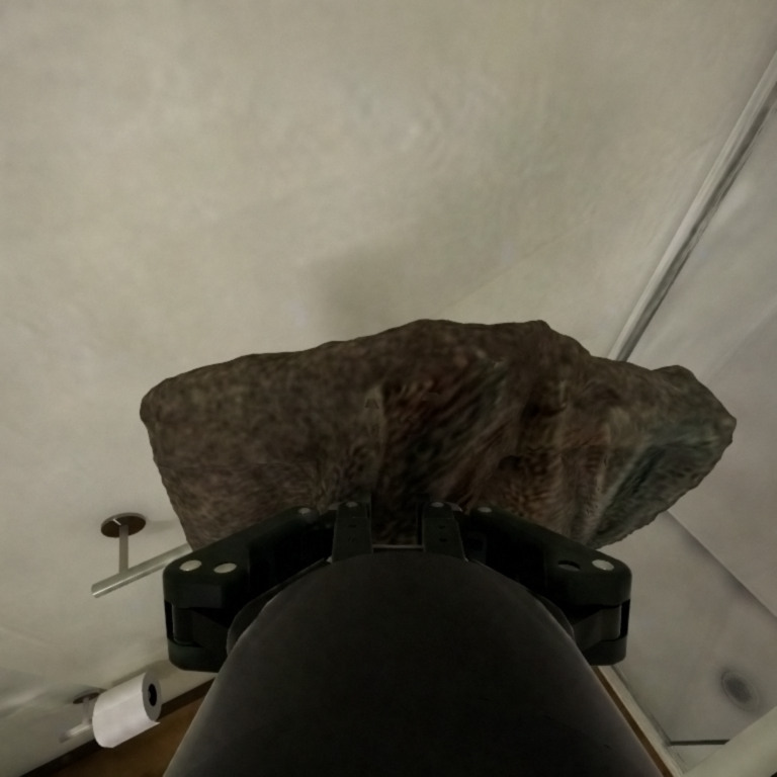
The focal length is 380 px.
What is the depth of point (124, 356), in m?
0.411
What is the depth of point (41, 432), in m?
0.428
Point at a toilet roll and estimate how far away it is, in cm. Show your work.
Pixel: (131, 707)
Edge pixels: (115, 687), (139, 733)
Size in the image = sqrt((139 - 115)^2 + (733 - 687)^2) = 52 px
Actual size ≈ 11.8 cm
Distance from the camera = focal length * actual size / size in the image = 380 * 11.8 / 52 = 86.2 cm
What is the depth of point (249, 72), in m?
0.302
